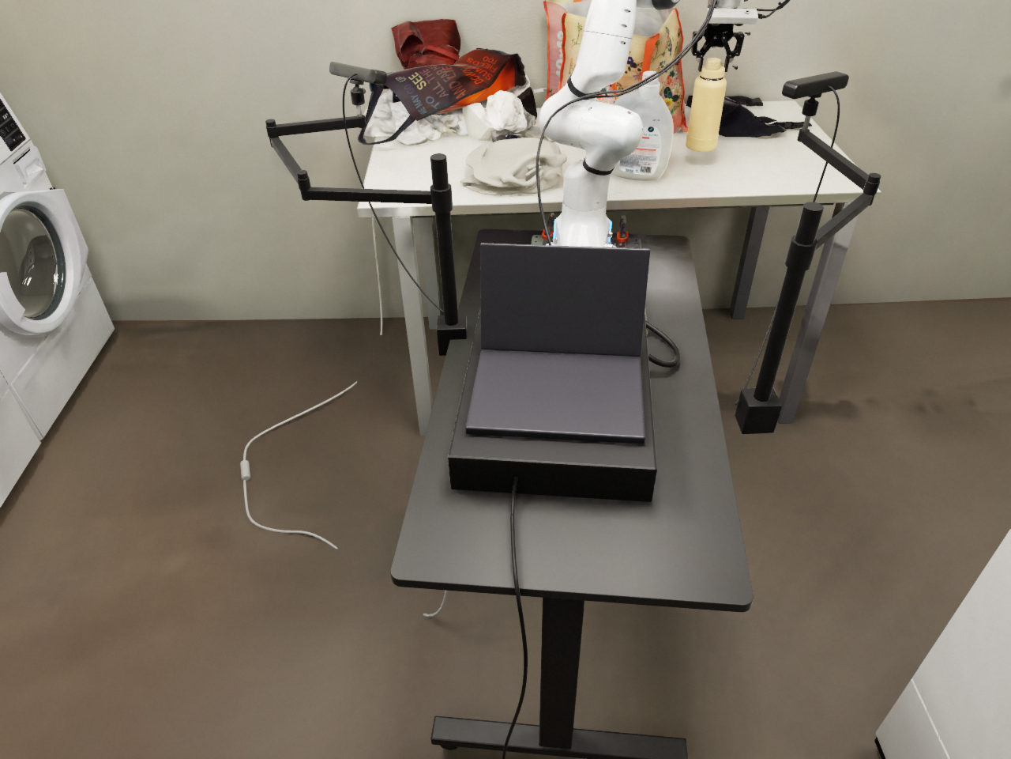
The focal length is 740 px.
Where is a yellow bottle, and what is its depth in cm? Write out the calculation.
Location: (700, 117)
Endpoints: (700, 151), (711, 79)
Size in the image = √((711 - 700)² + (151 - 79)²) = 73 px
Actual size ≈ 21.0 cm
Distance = focal length × actual size / size in the image = 740 × 21.0 / 73 = 212.9 cm
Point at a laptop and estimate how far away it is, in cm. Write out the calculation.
Location: (543, 318)
Endpoints: (555, 438), (561, 245)
Size in the image = √((561 - 555)² + (438 - 245)²) = 193 px
Actual size ≈ 37.8 cm
Distance = focal length × actual size / size in the image = 740 × 37.8 / 193 = 144.9 cm
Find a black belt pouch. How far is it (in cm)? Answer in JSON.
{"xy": [734, 114], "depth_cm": 247.2}
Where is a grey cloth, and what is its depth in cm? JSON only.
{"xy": [498, 168], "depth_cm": 216.7}
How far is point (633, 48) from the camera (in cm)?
222.3
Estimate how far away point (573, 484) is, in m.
1.348
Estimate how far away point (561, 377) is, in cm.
147.3
